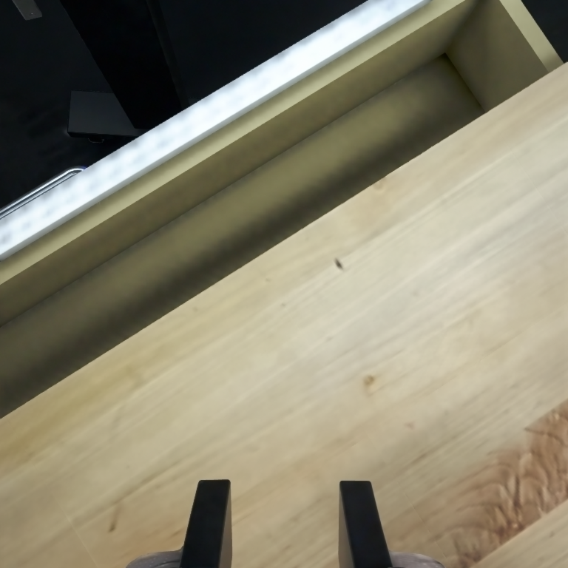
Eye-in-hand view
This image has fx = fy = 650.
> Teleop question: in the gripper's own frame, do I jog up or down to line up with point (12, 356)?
Down.
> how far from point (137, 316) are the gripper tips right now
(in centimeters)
Approx. 35.8 cm.
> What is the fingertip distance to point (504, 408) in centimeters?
Approx. 21.8 cm.
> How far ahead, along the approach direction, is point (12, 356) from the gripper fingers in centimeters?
Approx. 32.5 cm.
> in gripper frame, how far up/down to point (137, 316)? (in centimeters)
Down 3.6 cm.
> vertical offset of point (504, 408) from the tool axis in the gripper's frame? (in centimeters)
Down 4.5 cm.
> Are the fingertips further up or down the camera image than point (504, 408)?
Down.
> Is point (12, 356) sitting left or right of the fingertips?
Left.
